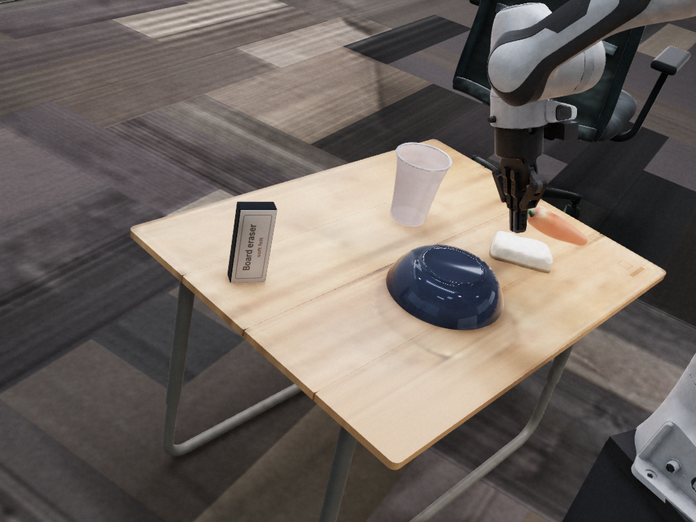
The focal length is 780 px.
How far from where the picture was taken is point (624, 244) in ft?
8.721

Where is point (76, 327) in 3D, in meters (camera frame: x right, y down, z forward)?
(-0.626, 0.153, 1.802)

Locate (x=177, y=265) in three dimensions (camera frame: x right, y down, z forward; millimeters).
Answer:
(-265, 7, 1217)

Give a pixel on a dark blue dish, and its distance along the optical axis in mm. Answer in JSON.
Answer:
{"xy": [466, 303], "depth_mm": 1216}

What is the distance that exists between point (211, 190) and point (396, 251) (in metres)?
1.176

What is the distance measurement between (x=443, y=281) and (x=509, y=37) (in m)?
0.383

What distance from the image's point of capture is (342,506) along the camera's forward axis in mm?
1536

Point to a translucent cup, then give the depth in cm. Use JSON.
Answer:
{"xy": [416, 187], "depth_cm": 139.7}

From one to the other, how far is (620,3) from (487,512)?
1.058 meters

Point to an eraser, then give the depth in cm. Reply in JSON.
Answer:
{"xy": [250, 255], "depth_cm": 118.5}

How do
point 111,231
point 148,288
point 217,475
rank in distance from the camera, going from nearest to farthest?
point 217,475 < point 148,288 < point 111,231

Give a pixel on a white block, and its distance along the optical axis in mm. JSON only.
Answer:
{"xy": [520, 251], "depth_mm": 1408}

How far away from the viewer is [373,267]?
1319 millimetres

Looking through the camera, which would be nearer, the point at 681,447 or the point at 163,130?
the point at 681,447

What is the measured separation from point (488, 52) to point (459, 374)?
49.15 inches

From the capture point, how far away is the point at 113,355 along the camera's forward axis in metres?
1.750

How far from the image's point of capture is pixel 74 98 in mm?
2748

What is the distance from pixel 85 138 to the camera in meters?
2.527

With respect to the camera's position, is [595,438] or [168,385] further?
[595,438]

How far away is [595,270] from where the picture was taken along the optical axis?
57.22 inches

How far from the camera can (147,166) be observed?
2.462m
